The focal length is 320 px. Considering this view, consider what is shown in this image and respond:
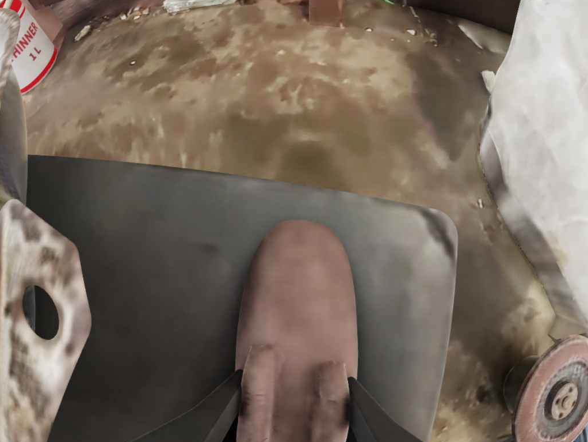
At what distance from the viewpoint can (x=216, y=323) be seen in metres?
0.108

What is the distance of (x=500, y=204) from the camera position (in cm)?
29.3

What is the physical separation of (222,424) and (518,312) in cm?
34.8

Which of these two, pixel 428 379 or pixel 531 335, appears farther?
pixel 531 335

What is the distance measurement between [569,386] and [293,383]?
246 mm

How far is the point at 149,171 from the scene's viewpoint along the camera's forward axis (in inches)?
4.93

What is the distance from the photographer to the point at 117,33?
403 millimetres

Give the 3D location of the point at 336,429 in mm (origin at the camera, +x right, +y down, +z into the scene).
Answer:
(12, 58, 75)

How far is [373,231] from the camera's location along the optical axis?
0.117 meters

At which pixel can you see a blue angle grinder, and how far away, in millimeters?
(559, 408), 158 millimeters

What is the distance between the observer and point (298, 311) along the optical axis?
9.9 centimetres

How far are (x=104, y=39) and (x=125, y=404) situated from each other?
541mm

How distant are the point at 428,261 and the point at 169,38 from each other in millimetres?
460

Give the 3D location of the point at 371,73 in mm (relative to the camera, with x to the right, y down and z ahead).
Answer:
(97, -187, 365)

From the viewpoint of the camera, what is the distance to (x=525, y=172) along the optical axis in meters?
0.211

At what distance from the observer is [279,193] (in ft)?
0.400

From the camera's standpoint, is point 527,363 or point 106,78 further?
point 106,78

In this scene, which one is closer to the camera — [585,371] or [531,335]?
[585,371]
